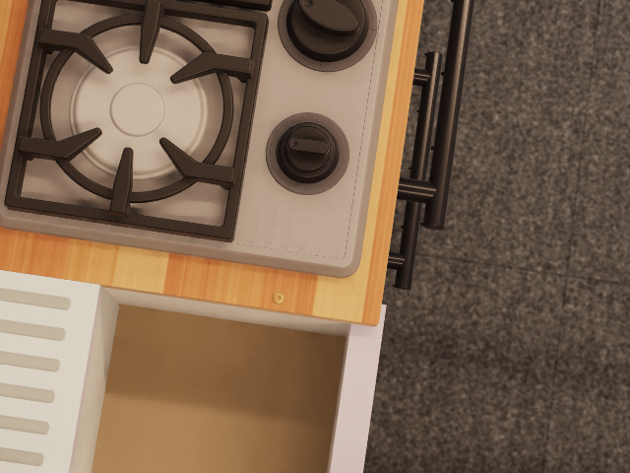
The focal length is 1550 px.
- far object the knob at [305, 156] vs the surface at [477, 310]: surface at [477, 310]
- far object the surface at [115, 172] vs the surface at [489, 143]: surface at [489, 143]
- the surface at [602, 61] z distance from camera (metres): 1.5
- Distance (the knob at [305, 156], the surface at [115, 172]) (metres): 0.1
